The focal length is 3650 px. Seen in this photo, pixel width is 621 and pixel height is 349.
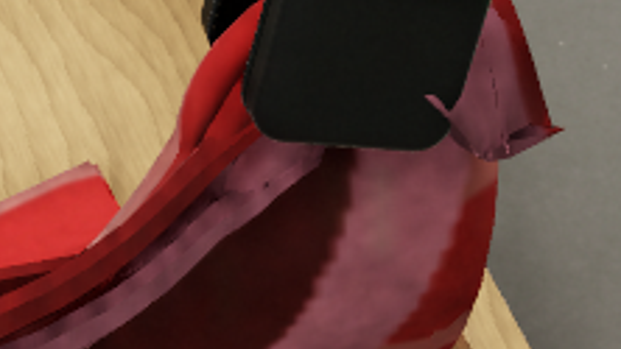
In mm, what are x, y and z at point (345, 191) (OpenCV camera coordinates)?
(4, 2, 395)

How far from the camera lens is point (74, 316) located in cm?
37.8

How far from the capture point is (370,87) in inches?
14.55

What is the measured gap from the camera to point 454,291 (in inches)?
16.31

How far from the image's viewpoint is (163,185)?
377 millimetres

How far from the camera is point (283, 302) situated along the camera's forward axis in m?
0.405

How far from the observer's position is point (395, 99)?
371 mm

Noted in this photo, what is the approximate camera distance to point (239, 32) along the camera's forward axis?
0.375 m

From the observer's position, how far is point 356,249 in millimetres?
401

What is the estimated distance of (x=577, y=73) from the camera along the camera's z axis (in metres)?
0.612
